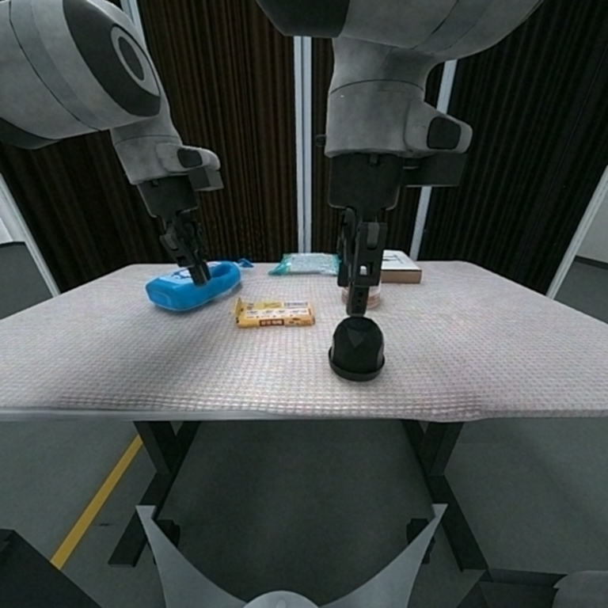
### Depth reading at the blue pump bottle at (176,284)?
49.8 cm

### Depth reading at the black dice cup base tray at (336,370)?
32.4 cm

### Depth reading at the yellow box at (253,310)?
47.5 cm

